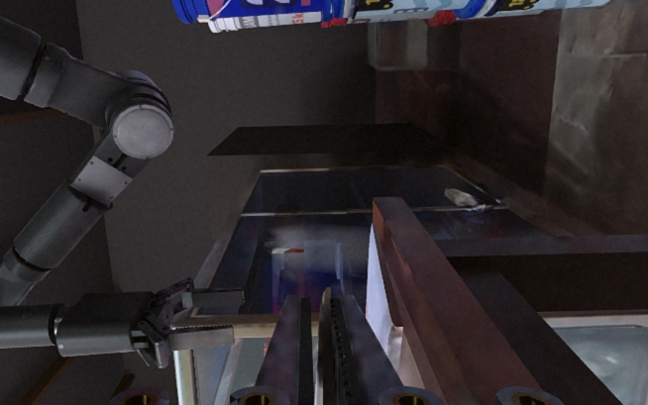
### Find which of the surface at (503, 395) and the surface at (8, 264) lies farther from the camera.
The surface at (8, 264).

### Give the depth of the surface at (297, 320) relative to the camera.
0.13m.

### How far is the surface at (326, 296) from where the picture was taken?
0.15m.

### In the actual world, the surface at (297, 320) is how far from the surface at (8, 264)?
0.57m.

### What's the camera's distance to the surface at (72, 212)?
0.54m.

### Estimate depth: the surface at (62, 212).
0.54m.

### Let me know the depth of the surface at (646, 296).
0.39m.

